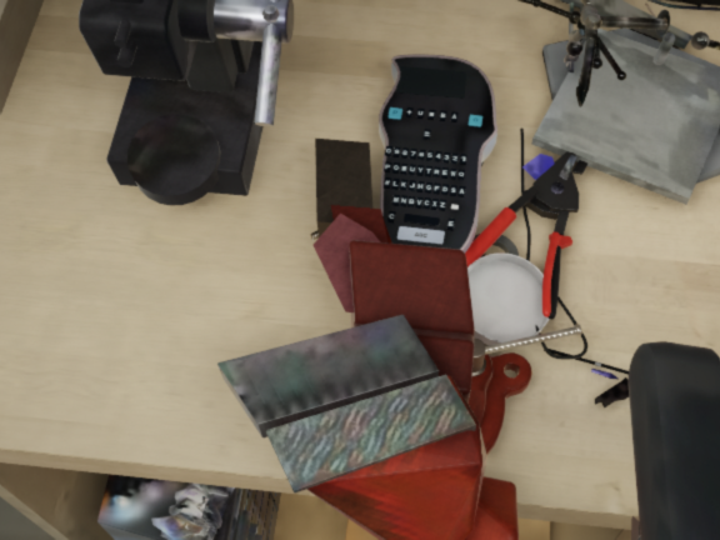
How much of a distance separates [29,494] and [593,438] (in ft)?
2.105

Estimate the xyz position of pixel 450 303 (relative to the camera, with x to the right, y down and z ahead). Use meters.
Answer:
(0.064, 0.023, 0.698)

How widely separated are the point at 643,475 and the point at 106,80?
0.733 m

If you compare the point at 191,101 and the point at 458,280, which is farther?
the point at 191,101

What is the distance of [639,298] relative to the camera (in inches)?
33.14

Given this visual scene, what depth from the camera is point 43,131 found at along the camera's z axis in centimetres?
94.6

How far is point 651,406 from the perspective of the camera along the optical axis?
0.398 meters

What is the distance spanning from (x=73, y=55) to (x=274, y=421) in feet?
1.735

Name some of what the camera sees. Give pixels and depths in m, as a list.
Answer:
- crimping pliers [563,198]: 0.870 m
- red bench vise [379,451]: 0.619 m
- black label maker [429,205]: 0.839 m

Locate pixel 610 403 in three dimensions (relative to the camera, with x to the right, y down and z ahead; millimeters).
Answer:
(201, 107, 792)

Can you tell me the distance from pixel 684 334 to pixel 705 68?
276mm

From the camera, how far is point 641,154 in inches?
35.01

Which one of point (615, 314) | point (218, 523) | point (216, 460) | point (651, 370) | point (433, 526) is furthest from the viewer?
point (218, 523)

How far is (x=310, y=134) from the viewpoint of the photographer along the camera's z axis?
3.071ft

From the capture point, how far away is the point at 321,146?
82.2 centimetres

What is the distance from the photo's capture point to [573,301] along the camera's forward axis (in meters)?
0.842

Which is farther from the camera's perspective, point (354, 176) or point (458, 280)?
point (354, 176)

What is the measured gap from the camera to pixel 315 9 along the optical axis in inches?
39.87
